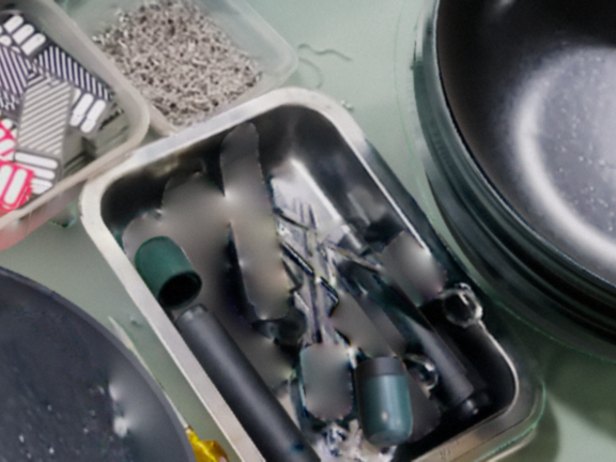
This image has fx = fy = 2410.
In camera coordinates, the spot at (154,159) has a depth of 4.6 ft.
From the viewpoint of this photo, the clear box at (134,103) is 4.6 ft away.
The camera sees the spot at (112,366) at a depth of 4.2 ft.
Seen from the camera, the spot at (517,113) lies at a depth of 4.7 ft.
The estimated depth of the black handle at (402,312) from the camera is 4.6 ft.
